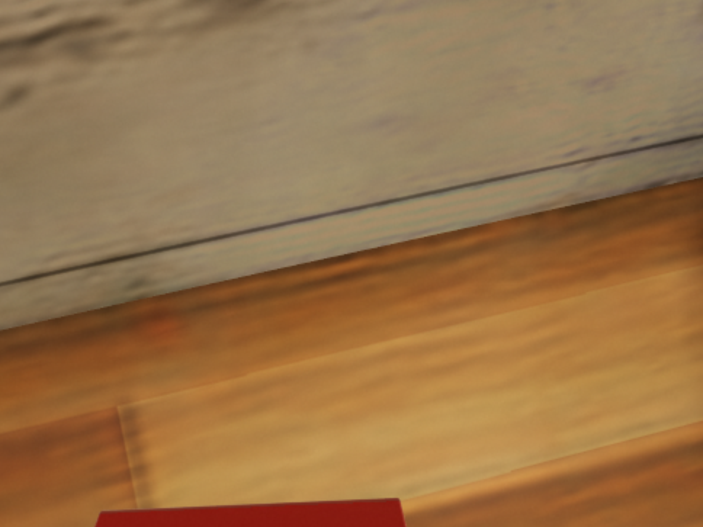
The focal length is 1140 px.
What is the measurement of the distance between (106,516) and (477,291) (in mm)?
110

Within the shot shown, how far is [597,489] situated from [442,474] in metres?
0.03

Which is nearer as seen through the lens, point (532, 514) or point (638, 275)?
point (532, 514)

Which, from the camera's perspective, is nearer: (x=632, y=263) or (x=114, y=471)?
(x=114, y=471)

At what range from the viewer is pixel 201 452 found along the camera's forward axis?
18.6cm

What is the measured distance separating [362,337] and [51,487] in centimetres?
5.8

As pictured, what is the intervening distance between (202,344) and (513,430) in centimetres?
5.5

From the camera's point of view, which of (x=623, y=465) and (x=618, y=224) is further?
(x=618, y=224)

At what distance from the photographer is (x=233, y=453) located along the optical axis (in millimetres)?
186

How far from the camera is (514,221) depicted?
21.3 centimetres

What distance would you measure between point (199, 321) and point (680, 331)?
8.5cm

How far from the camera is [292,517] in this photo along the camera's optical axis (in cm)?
10.5

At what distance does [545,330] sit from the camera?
20.1 cm

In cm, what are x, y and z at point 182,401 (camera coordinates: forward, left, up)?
(19.0, 2.8, -2.3)

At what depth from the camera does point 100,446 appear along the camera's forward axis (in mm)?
185

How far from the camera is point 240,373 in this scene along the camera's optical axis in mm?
193

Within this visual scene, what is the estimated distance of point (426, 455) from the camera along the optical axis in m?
0.19

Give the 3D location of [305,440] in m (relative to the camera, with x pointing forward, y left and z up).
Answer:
(0.188, 0.008, -0.029)

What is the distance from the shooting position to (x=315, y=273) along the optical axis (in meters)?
0.20

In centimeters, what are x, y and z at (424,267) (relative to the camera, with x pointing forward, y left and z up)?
(20.6, -1.3, -0.1)
